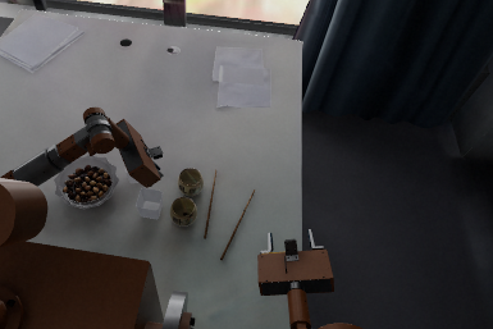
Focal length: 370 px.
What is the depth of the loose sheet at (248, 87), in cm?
136.6
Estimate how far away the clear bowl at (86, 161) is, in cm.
107.4
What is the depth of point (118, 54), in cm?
147.0
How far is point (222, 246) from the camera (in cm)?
103.1
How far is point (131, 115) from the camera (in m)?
1.292
